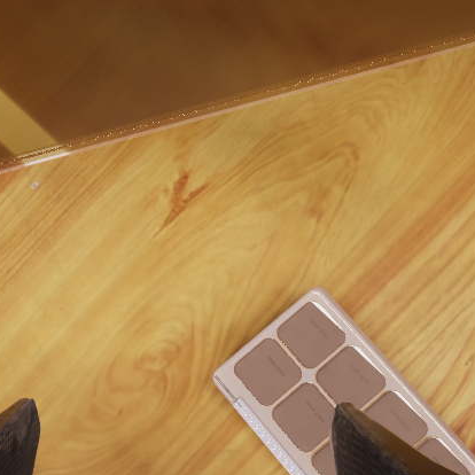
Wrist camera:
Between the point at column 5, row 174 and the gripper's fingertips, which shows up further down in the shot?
the gripper's fingertips

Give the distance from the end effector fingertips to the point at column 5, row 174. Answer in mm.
around 160 mm

